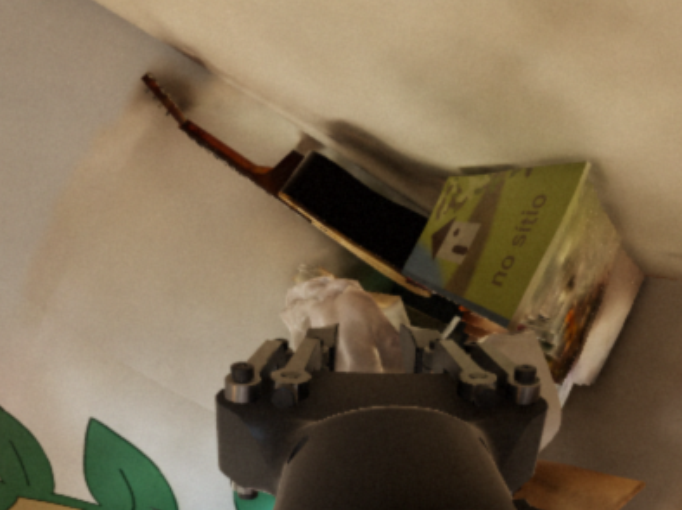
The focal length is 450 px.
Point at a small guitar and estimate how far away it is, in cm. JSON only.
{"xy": [347, 213], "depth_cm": 53.5}
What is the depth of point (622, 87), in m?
0.214
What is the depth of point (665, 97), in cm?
19.6
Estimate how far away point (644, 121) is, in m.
0.225
